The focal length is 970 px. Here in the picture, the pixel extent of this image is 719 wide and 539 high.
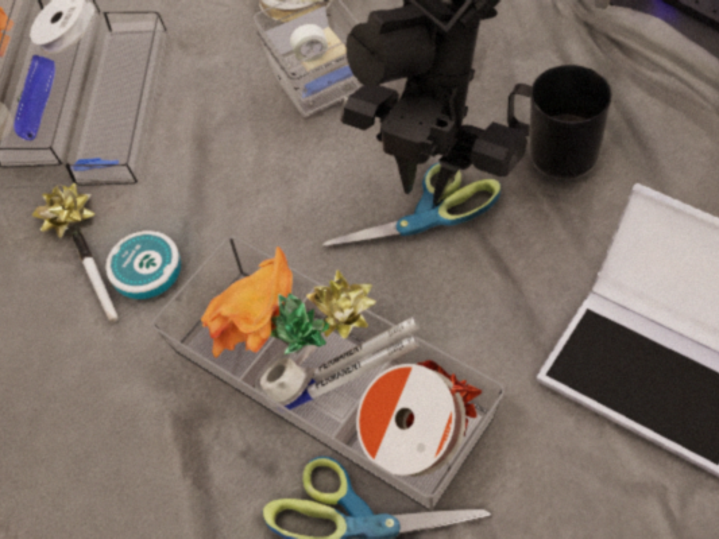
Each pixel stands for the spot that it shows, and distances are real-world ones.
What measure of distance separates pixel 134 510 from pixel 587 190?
57.9cm

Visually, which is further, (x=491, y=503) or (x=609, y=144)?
(x=609, y=144)

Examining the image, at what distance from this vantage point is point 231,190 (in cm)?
111.8

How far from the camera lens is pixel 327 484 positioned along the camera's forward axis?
2.998 feet

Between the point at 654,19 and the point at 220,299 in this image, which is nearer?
the point at 220,299

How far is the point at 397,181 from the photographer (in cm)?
110.3

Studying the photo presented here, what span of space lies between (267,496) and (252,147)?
0.430 meters

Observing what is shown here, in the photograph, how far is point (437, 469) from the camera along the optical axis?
872mm

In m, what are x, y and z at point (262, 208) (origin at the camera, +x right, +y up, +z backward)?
(-0.109, 0.069, -1.098)

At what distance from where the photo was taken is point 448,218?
1049 millimetres

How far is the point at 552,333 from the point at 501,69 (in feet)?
1.213

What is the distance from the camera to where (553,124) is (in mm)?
999

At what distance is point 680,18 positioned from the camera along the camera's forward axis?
1197mm

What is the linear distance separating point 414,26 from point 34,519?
58.0cm

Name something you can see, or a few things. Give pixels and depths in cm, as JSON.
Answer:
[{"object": "green bow", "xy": [300, 332], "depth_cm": 91.0}, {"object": "orange cloth", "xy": [251, 301], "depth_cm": 94.6}, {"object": "black mug", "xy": [576, 147], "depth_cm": 102.1}, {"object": "marker", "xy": [329, 368], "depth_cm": 93.9}]

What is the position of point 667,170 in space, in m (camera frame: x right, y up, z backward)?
(0.342, 0.110, -1.074)

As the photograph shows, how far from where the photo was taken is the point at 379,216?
107.8 centimetres

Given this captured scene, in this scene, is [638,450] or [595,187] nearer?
[638,450]
